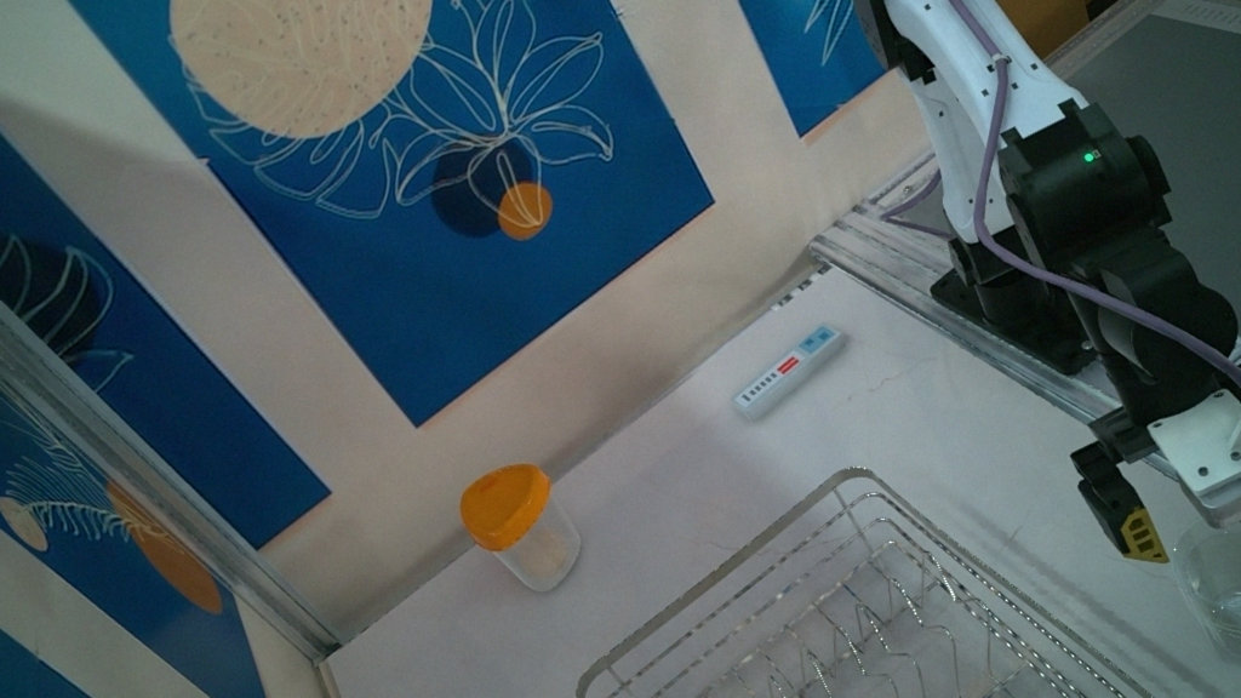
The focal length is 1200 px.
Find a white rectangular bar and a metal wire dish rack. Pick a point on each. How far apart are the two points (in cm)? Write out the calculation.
White rectangular bar: at (781, 383), depth ≈ 125.0 cm
Metal wire dish rack: at (835, 479), depth ≈ 99.6 cm
Offset in the image plane ≈ 7.3 cm
Depth offset = 125.0 - 99.6 = 25.4 cm
Straight-line distance = √(offset in the image plane² + depth offset²) = √(7.3² + 25.4²) = 26.4 cm
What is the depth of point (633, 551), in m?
1.203
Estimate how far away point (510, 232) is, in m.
1.256
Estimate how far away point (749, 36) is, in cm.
128.8
